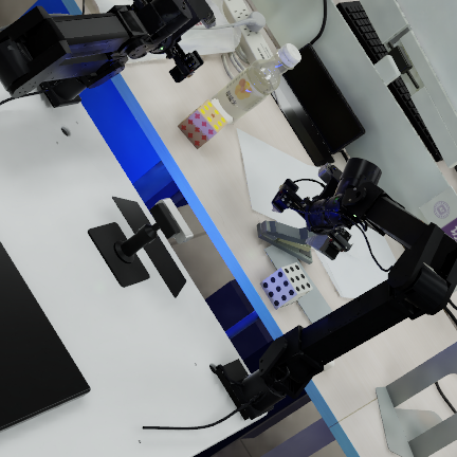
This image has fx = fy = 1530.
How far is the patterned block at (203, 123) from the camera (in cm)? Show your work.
Actual size ≈ 7.6 cm
Edge pixels: (187, 137), (218, 111)
Apparent size = √((218 - 187)² + (137 - 111)²) = 40 px
Depth = focal length × actual size / apparent size = 1530 × 7.6 / 40 = 290.7 cm
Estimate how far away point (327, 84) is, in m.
3.170
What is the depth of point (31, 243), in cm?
231.4
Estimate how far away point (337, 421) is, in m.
2.689
